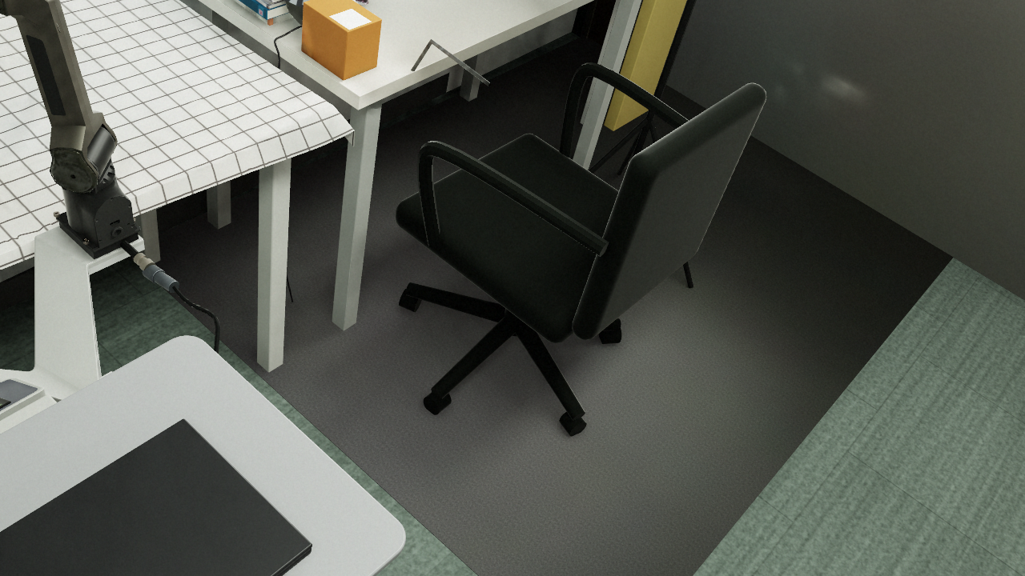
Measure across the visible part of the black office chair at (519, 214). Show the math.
Real size ≈ 56.7 cm
Endpoints: (417, 168), (663, 280)
Apparent size = √((663 − 417)² + (280 − 168)²) = 270 px
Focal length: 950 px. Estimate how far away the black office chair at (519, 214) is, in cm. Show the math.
Distance = focal length × real size / apparent size = 950 × 56.7 / 270 = 199.5 cm
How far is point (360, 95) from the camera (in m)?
1.803
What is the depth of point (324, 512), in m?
1.098
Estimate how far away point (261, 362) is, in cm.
223.4
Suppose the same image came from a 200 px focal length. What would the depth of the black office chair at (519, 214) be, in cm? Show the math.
Distance = focal length × real size / apparent size = 200 × 56.7 / 270 = 42.0 cm
